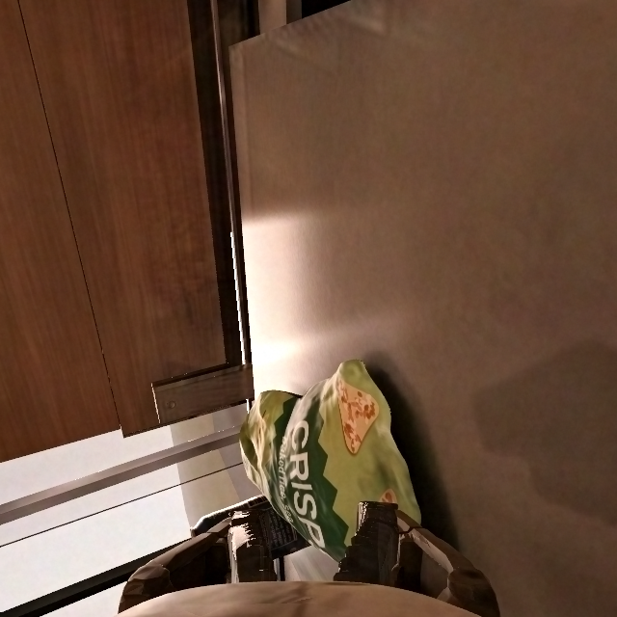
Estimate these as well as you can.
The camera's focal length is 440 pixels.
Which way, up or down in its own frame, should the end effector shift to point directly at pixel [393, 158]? Up
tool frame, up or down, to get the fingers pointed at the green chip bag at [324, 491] Down
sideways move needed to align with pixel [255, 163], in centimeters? Left 5.2 centimeters
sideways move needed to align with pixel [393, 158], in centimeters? Right 4.2 centimeters
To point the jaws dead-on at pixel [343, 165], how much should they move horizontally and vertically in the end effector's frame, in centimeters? Right 2.0 centimeters, then up 19.1 centimeters
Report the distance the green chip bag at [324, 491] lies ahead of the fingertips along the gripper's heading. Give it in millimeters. 102 millimeters
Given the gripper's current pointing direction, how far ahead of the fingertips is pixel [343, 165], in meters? 0.070 meters
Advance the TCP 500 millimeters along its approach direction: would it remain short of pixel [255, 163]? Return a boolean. False
